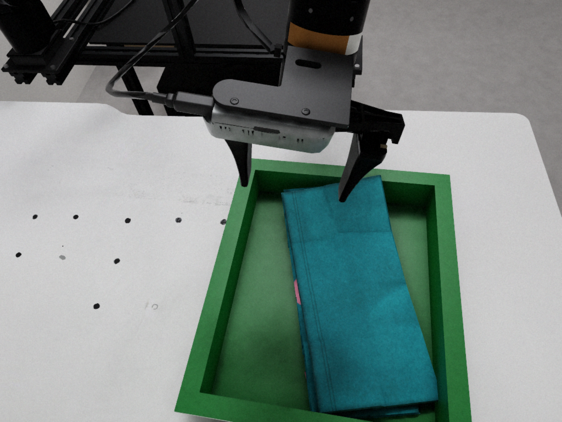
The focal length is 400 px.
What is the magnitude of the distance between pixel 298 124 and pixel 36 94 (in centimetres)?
182.8

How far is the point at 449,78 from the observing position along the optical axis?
6.181 ft

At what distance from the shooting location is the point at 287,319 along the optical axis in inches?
20.59

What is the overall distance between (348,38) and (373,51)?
6.321 feet

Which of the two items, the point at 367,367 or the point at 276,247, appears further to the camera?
the point at 276,247

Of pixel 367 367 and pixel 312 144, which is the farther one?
pixel 367 367

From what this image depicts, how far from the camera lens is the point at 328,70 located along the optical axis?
0.892 ft

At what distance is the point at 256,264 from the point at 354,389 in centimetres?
20.9

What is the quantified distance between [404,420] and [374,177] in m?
0.31

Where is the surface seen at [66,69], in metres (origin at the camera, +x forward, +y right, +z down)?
(0.848, -0.456, -0.300)

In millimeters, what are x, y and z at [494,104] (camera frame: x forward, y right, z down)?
(1772, 946, -471)

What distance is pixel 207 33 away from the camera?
898 mm

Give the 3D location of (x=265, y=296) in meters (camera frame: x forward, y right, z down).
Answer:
(0.543, -0.021, 0.116)

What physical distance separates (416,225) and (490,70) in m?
1.68

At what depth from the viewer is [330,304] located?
517 mm

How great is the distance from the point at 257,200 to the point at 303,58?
37.2cm

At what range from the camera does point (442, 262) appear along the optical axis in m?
0.50

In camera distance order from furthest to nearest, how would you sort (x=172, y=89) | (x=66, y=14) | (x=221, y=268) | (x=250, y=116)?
(x=172, y=89) > (x=66, y=14) > (x=221, y=268) > (x=250, y=116)

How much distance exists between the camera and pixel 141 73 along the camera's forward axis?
6.724ft

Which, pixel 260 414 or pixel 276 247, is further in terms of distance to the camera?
pixel 276 247

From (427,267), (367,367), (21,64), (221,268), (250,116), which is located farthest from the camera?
(21,64)

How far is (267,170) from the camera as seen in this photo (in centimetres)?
59.6

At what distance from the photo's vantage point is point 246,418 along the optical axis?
16.30 inches
